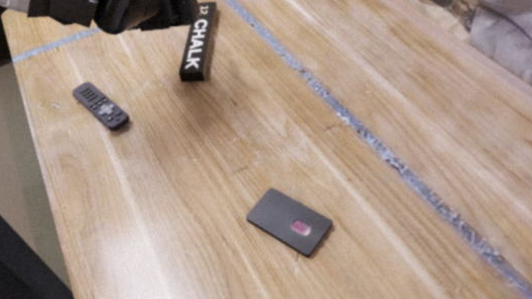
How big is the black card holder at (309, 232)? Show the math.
Physical span ≈ 10.2 cm
Opposite edges: (258, 201), (322, 241)
Apparent span = sqrt((322 - 258)^2 + (241 - 201)^2) = 75 px
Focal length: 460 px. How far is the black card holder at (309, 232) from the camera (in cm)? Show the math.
Depth = focal length * physical span / apparent span = 460 * 10.2 / 75 = 62.6 cm
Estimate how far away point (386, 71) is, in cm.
77.6
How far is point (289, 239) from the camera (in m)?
0.591
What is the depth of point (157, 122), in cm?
77.4
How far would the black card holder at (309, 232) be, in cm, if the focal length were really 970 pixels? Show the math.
Depth = focal length * physical span / apparent span = 970 * 10.2 / 75 = 131.9 cm
